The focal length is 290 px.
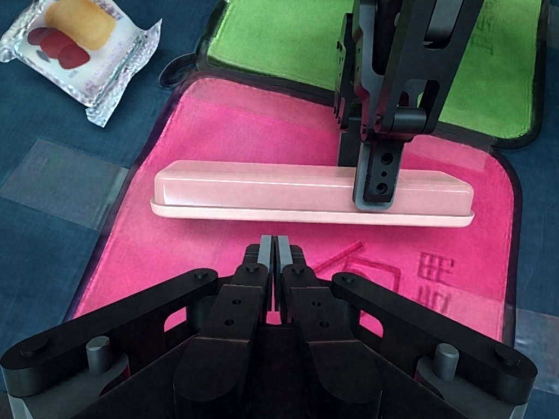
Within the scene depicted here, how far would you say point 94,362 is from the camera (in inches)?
2.74

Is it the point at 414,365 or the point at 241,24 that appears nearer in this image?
the point at 414,365

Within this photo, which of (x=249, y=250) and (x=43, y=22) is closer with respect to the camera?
(x=249, y=250)

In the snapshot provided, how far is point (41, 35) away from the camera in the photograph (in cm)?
22.6

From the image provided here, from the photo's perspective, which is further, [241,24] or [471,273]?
[241,24]

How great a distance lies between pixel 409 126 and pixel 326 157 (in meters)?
0.109

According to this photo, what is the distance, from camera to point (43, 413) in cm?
6.1

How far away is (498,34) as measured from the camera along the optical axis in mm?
276

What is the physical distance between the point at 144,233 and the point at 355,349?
0.193 metres

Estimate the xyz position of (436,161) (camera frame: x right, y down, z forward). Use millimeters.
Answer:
(129, -40, 240)

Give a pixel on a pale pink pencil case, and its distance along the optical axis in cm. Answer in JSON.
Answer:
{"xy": [171, 197], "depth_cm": 17.0}

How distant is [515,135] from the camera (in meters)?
0.251

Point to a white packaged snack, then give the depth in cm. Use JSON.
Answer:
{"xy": [91, 46], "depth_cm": 22.9}

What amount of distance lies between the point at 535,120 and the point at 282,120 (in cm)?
21.9

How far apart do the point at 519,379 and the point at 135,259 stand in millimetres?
215

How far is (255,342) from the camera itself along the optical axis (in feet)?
0.244

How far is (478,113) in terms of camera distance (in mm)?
255

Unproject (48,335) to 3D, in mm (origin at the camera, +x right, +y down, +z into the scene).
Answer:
(-57, 31, 72)

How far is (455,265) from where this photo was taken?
22.0 centimetres
